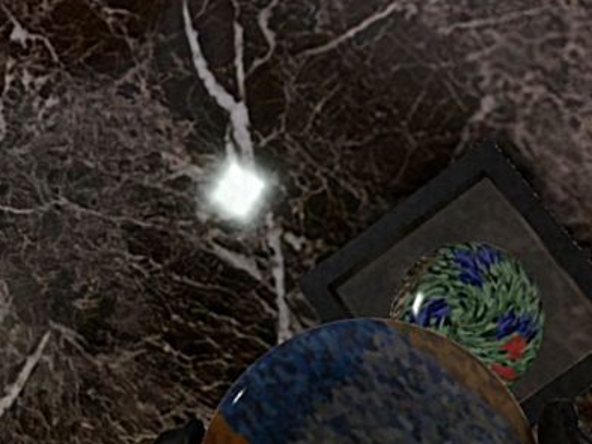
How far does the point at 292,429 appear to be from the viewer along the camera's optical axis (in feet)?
0.315

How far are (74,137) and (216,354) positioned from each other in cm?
9.6

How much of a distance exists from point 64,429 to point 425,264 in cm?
13.3

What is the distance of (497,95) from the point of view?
235mm

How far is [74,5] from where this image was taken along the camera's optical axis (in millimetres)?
292

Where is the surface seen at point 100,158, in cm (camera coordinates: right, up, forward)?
(-6.9, 2.3, 27.7)

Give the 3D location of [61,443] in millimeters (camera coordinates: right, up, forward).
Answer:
(-76, -72, 263)

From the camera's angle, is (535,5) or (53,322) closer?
(535,5)

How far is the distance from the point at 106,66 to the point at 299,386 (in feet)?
0.698

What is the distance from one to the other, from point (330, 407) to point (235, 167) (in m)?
0.170

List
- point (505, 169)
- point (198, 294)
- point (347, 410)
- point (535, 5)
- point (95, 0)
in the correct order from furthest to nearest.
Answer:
point (95, 0), point (198, 294), point (535, 5), point (505, 169), point (347, 410)

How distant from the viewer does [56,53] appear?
0.954ft

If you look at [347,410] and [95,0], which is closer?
[347,410]

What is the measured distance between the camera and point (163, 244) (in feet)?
0.864

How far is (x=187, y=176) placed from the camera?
0.265 m

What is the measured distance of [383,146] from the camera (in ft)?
0.800

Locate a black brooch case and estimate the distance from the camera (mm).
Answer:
(487, 199), 219 mm

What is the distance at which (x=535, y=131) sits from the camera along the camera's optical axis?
0.229 meters
